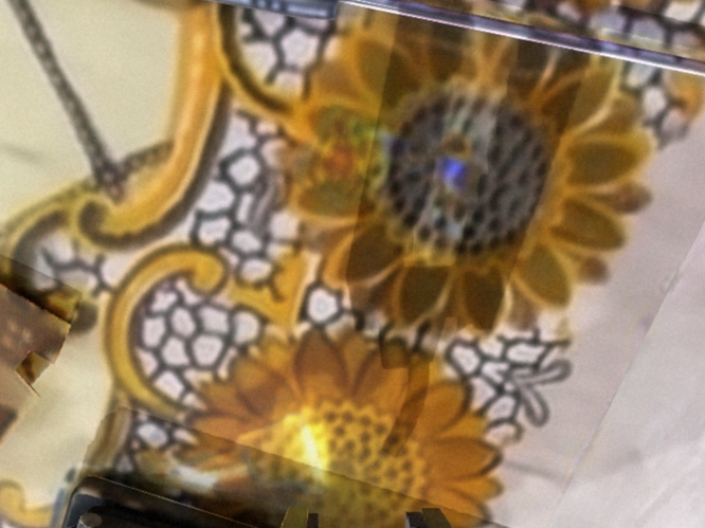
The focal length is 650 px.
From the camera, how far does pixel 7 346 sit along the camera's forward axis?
0.149 meters

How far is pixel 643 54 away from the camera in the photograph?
0.138 m

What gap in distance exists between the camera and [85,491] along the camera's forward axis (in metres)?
0.155

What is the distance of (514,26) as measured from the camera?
13.5 cm

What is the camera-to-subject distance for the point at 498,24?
0.135 metres

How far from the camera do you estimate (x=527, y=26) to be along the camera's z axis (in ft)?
0.446

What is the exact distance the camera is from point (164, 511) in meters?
0.157

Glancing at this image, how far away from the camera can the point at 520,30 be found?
13.6 centimetres

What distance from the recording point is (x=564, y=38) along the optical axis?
0.136 m

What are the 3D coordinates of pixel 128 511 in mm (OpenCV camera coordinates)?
(-55, 61, 156)
